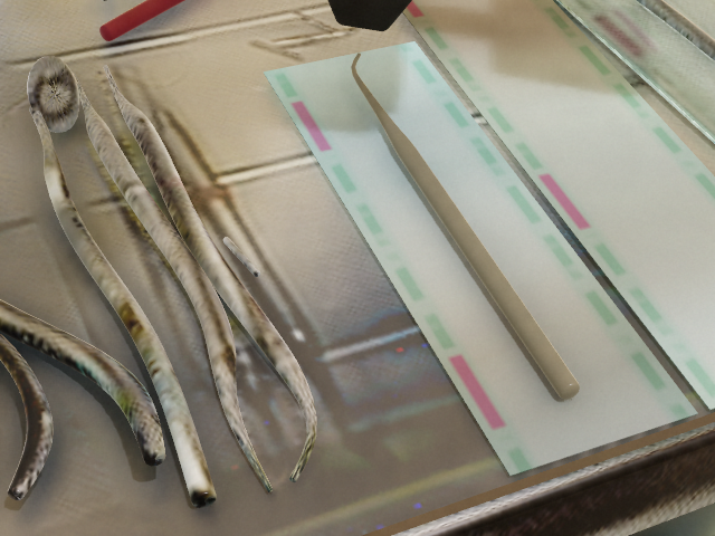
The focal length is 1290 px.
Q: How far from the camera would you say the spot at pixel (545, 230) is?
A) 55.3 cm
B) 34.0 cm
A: B
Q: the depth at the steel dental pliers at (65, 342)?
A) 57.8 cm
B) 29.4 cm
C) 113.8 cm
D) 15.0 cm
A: B
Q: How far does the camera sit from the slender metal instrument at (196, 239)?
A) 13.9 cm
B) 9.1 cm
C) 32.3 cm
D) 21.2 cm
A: C
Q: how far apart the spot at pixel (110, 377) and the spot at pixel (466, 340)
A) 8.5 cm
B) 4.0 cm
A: A
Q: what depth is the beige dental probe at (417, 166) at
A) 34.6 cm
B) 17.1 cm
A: A
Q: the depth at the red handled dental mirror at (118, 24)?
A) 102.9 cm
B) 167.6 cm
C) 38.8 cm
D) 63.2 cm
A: C
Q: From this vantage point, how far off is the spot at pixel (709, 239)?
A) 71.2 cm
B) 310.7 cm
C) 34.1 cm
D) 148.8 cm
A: C
